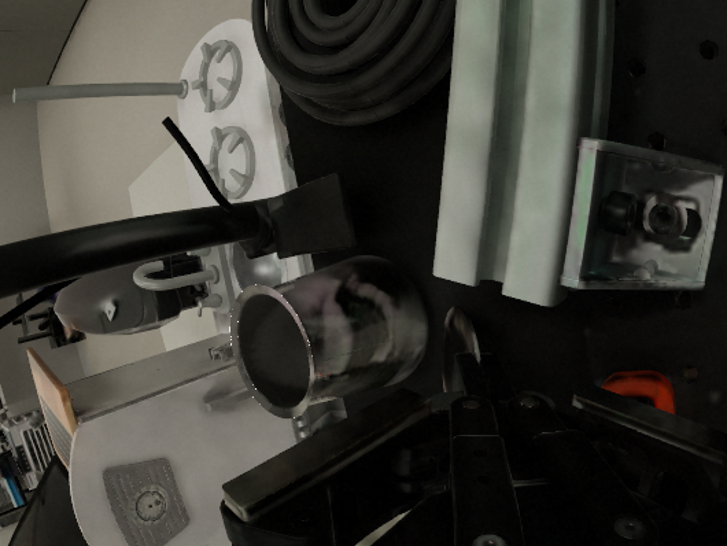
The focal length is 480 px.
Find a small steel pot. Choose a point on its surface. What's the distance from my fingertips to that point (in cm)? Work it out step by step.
Where the fingertips would meet: at (474, 378), depth: about 17.1 cm
Small steel pot: at (376, 340), depth: about 18.6 cm
Forward = object depth - fingertip depth = 18.6 - 17.1 = 1.5 cm
Right of the fingertips: about -3.6 cm
Down from the fingertips: about -1.3 cm
Distance = sqrt(forward^2 + right^2 + down^2) = sqrt(1.5^2 + (-3.6)^2 + (-1.3)^2) = 4.1 cm
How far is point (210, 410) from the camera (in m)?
0.574
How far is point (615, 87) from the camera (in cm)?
13.1
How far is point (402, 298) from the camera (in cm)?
19.9
